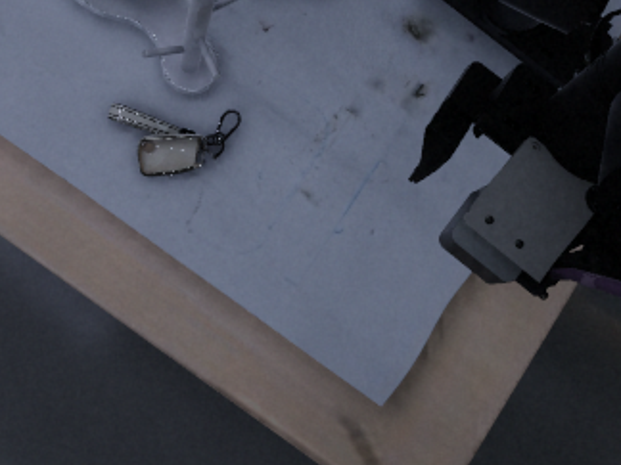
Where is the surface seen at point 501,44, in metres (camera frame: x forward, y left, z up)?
(0.992, -0.188, 0.190)

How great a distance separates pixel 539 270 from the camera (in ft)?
1.79

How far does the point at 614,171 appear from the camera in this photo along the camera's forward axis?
459mm

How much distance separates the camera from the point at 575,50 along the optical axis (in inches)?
38.44

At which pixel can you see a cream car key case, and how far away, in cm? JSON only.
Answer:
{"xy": [158, 159], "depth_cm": 92.4}

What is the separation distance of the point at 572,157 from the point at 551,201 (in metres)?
0.03

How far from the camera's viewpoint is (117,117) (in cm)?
91.2

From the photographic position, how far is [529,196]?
0.55 m

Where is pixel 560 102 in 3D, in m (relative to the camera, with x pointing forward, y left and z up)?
(0.557, -0.136, 0.074)

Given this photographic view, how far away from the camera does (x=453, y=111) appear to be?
1.947ft

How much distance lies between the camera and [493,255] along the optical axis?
54.5 cm

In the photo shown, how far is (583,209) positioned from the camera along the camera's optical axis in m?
0.56
